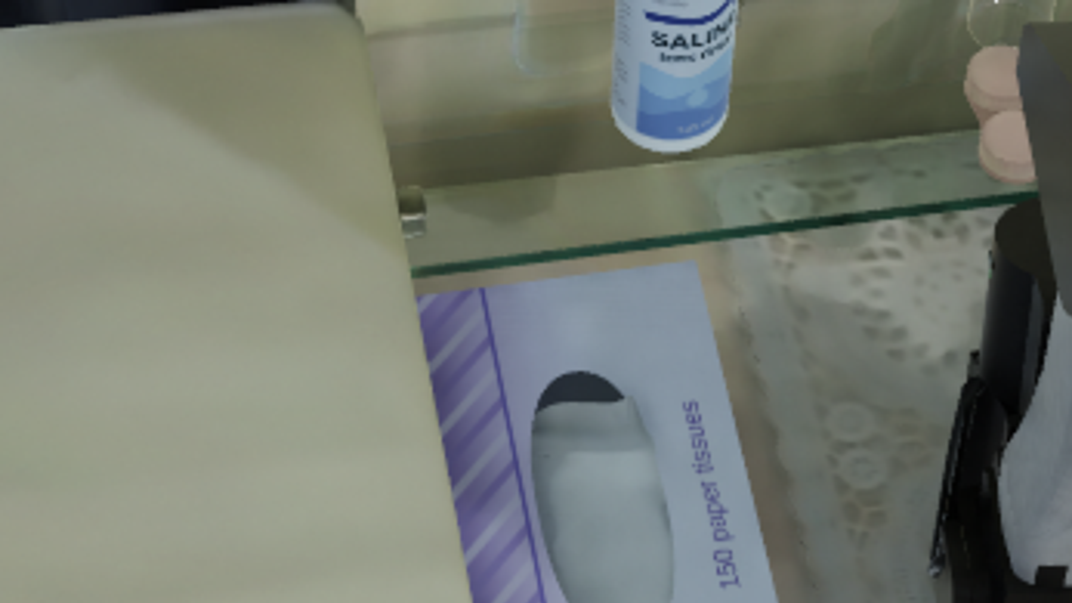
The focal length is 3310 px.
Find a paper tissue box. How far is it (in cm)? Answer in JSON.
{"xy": [597, 533], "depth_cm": 117.9}
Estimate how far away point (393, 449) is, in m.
1.15
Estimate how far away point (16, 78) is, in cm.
123.2
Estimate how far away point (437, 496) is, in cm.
113.6
